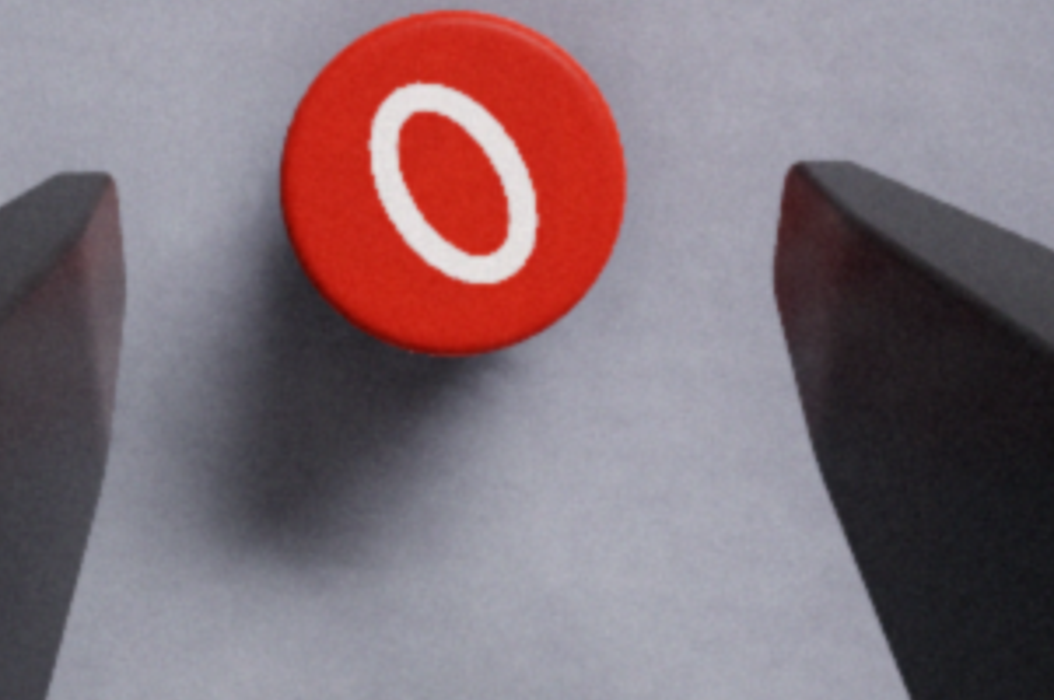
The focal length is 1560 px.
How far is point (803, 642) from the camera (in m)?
0.15
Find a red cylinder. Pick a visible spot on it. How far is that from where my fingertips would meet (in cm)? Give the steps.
Where the fingertips would meet: at (448, 237), depth ~ 11.3 cm
Red cylinder: at (491, 232), depth ~ 12.6 cm
Forward = object depth - fingertip depth = 12.6 - 11.3 = 1.3 cm
Right of the fingertips ~ 0.5 cm
Down from the fingertips ~ 0.0 cm
Straight-line distance = sqrt(forward**2 + right**2 + down**2) = sqrt(1.3**2 + 0.5**2 + 0.0**2) = 1.4 cm
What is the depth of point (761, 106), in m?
0.15
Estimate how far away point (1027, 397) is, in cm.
7.6
